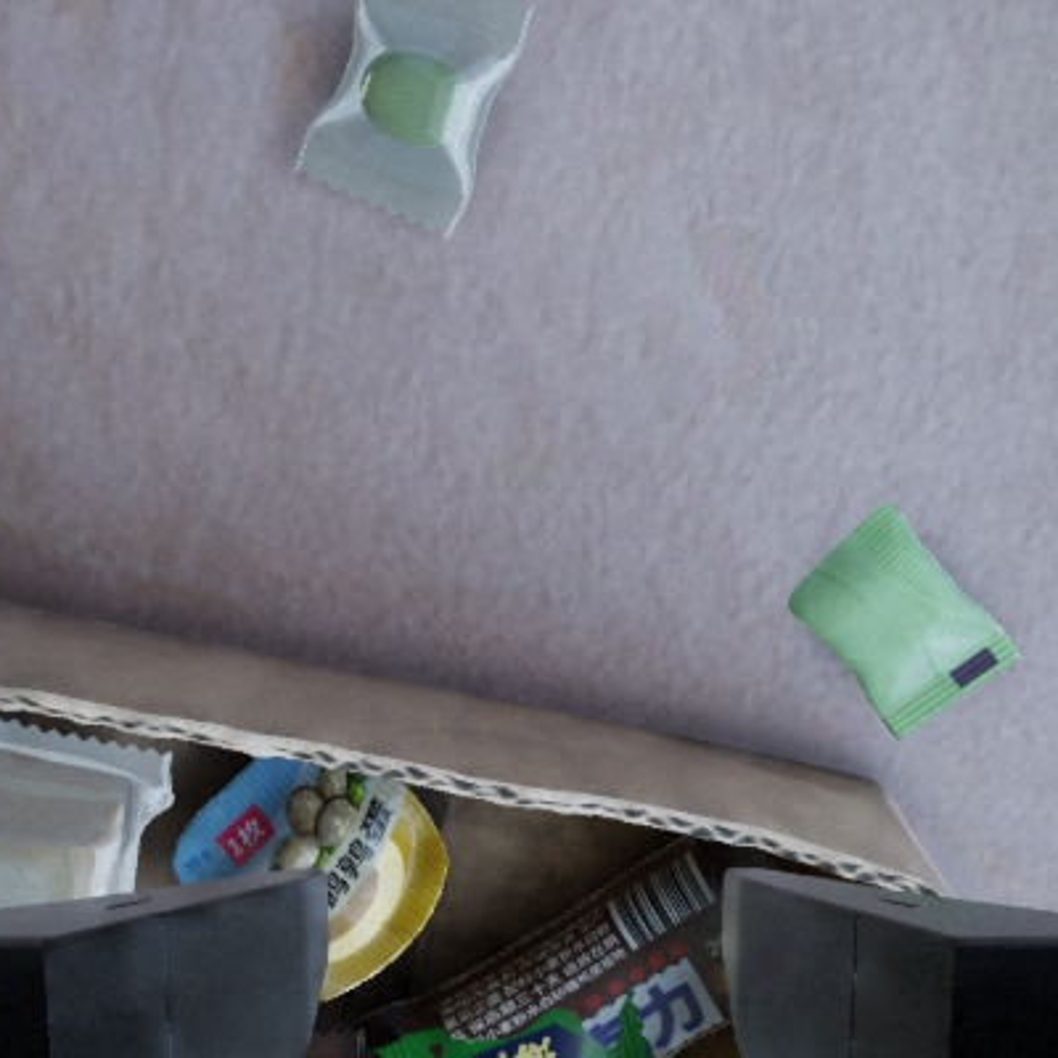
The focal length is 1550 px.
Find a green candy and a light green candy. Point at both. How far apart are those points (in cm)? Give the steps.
Green candy: pixel (427, 167), depth ~ 24.8 cm
Light green candy: pixel (876, 609), depth ~ 27.9 cm
Difference in the image plane ~ 10.7 cm
Depth difference = 27.9 - 24.8 = 3.1 cm
Distance = sqrt(difference in the image plane**2 + depth difference**2) = sqrt(10.7**2 + 3.1**2) = 11.1 cm
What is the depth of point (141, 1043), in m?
0.117
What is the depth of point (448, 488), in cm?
27.2
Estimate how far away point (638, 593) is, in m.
0.280
